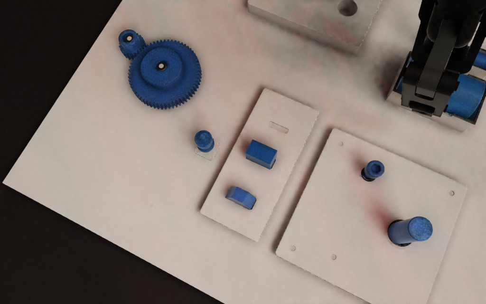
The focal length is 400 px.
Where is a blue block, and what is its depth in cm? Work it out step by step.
Location: (241, 199)
Edges: (228, 190), (253, 203)
Apparent span = √((253 − 228)² + (203 − 190)²) = 28 px
Actual span ≈ 2.1 cm
Distance = focal length × actual span / apparent span = 400 × 2.1 / 28 = 30.0 cm
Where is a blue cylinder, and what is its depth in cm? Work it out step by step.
Location: (403, 233)
Edges: (409, 218), (411, 242)
Apparent span = √((411 − 409)² + (242 − 218)²) = 24 px
Actual span ≈ 1.6 cm
Distance = focal length × actual span / apparent span = 400 × 1.6 / 24 = 26.7 cm
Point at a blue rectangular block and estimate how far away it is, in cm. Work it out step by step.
Location: (265, 154)
Edges: (247, 148), (274, 160)
Apparent span = √((274 − 247)² + (160 − 148)²) = 30 px
Actual span ≈ 2.4 cm
Distance = focal length × actual span / apparent span = 400 × 2.4 / 30 = 32.0 cm
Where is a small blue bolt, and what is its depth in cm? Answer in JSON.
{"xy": [378, 167], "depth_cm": 29.3}
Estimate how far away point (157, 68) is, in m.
0.33
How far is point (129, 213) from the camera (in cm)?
31.6
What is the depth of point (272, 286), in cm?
29.6
